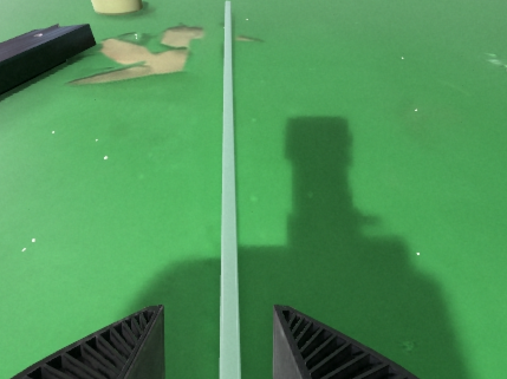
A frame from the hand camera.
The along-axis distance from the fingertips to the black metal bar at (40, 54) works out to 0.22m.
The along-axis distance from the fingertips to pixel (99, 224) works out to 0.08m.
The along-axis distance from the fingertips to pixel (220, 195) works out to 0.10m.
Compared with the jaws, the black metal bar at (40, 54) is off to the left.
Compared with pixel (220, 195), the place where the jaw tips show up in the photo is lower.
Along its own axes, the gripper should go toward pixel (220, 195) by 0.01m to the left and 0.04m up.
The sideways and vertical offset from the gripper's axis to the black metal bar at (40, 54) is 0.20m to the left and 0.19m up.
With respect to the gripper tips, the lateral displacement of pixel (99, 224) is 0.08m to the left.
